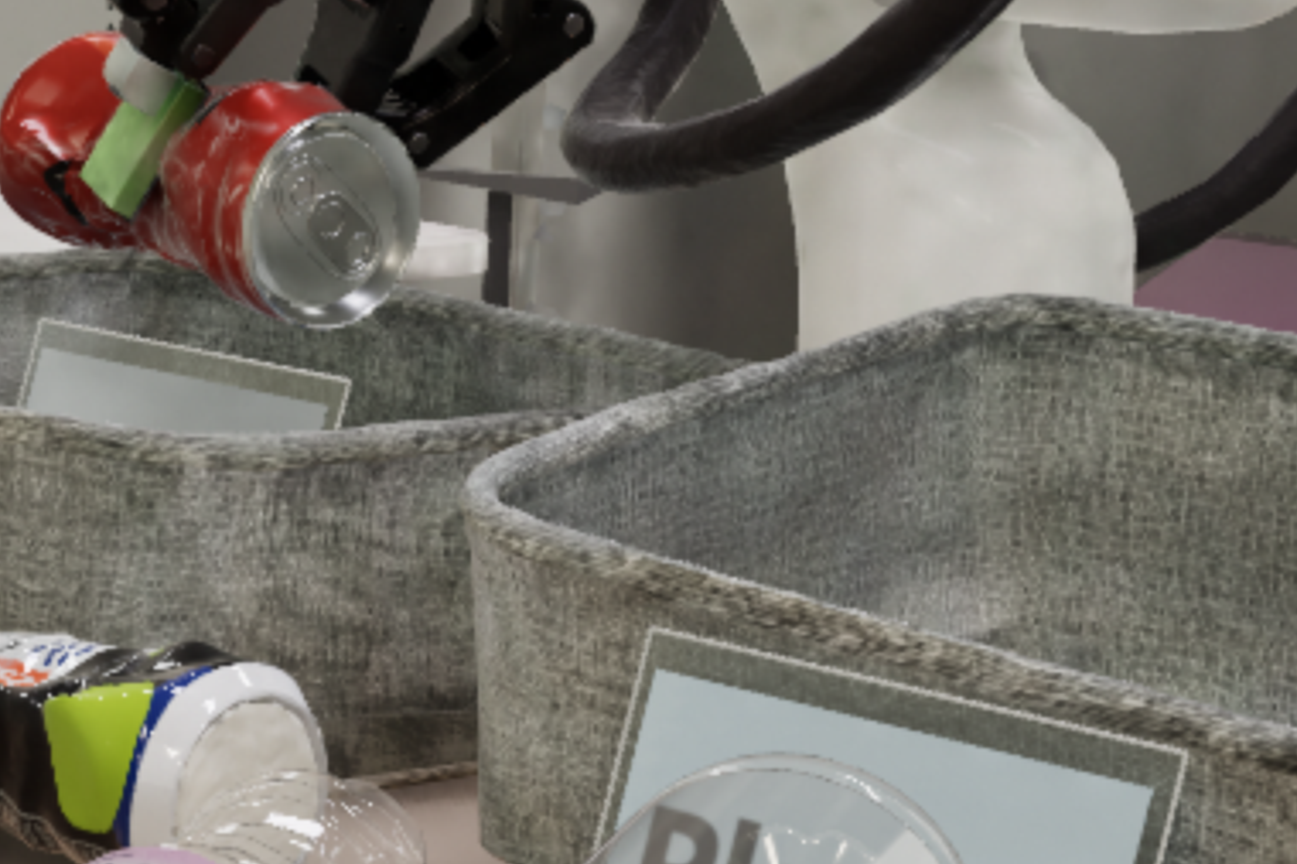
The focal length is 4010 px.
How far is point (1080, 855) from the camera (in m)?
0.711
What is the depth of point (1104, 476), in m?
0.963
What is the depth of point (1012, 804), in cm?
72.1
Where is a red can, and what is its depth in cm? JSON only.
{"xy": [305, 233], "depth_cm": 92.7}
